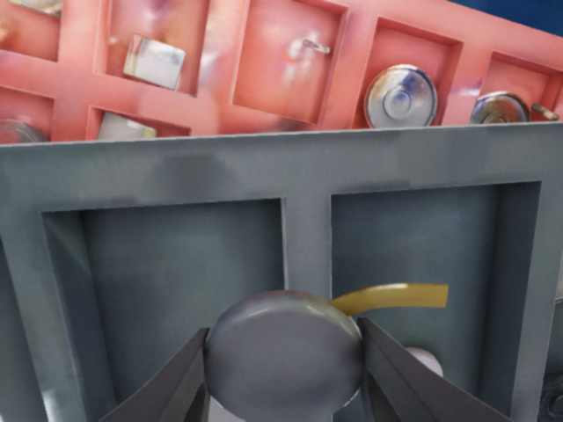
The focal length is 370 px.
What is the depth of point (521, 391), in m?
0.220
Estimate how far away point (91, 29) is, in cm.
18.7
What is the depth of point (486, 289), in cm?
23.8
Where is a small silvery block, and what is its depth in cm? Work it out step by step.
Location: (139, 62)
Edge pixels: (146, 81), (160, 42)
Size in pixels = √((160 − 146)² + (81 − 42)²) = 41 px
Actual size ≈ 2.2 cm
Depth = focal length × actual size ÷ size in pixels = 370 × 2.2 ÷ 41 = 19.9 cm
